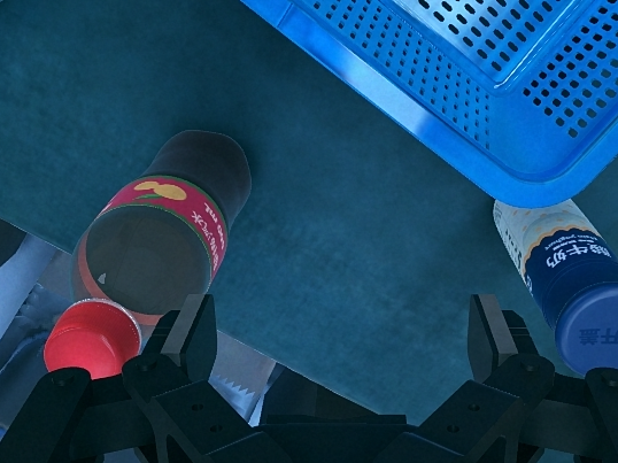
sideways alignment to the spot at pixel <373, 62> = right 13 millimeters
jaw tips to the blue basket near <517, 143> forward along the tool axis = 200 millimeters
left-right and up-down from the gripper's centerline to the blue basket near <517, 143> = right 96 millimeters and up 3 millimeters
TCP centering move for the spot at pixel <191, 83> = left 101 millimeters and up 26 millimeters
the soda bottle near <205, 179> forward offset from the fingertips along the gripper's pointing direction = 167 millimeters
the soda bottle near <205, 179> L/R of the jaws = left
